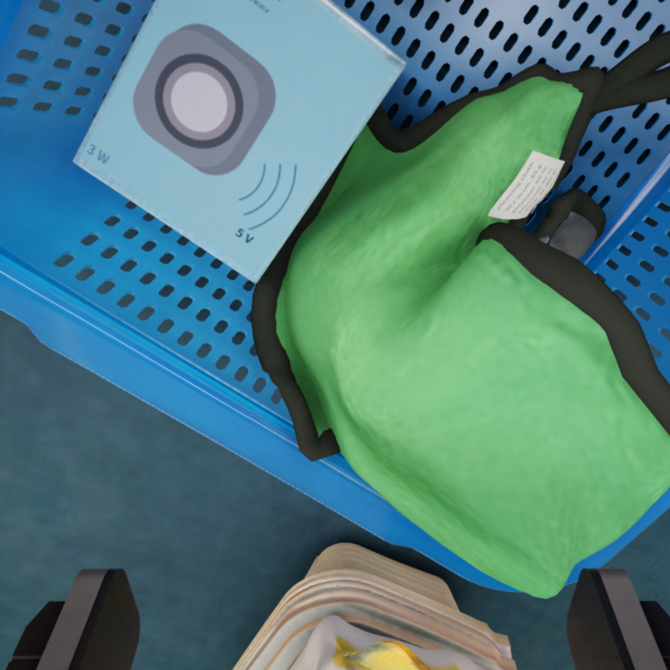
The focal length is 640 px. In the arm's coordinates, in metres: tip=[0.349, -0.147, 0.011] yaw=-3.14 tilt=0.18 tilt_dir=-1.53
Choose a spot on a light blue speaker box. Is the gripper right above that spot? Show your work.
Light blue speaker box: at (251, 110)
Going straight down, the gripper lands at: (357, 386)
Error right in the picture ≈ -0.034 m
Error up in the picture ≈ 0.079 m
Picture right, in the arm's axes = (cos(yaw), sin(yaw)) = (cos(-3.14), sin(-3.14)) = (-1.000, -0.002)
Picture up, in the arm's axes = (-sin(yaw), cos(yaw)) = (0.002, -1.000)
Move = error right × picture right + error up × picture up = -0.034 × (-1.000, -0.002) + 0.079 × (0.002, -1.000) = (0.034, -0.079) m
New position = tip + move = (0.349, -0.147) + (0.034, -0.079) = (0.383, -0.226) m
Length of the move = √(0.034² + (-0.079)²) = 0.086 m
Lined up (within 0.02 m)? 0.086 ≥ 0.02, so no
